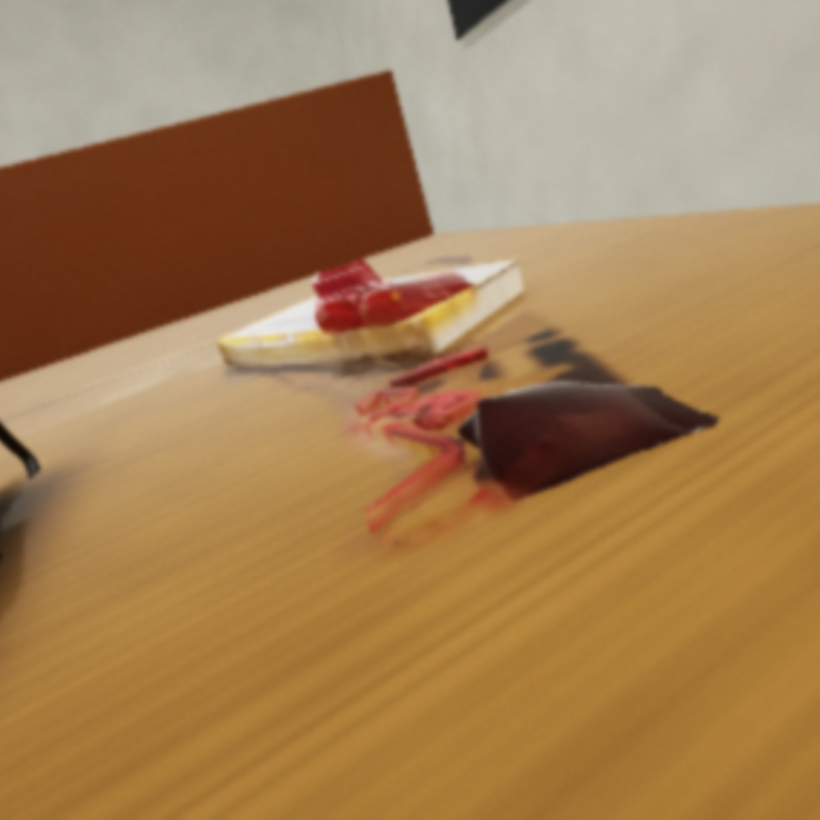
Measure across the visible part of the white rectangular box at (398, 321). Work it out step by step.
Physical span ≈ 43.6 cm
Edges: (224, 358), (509, 299)
Span in the image = √((509 − 224)² + (358 − 299)²) = 291 px
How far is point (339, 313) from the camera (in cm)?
61.3
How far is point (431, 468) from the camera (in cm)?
34.8
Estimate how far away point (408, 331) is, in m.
0.578
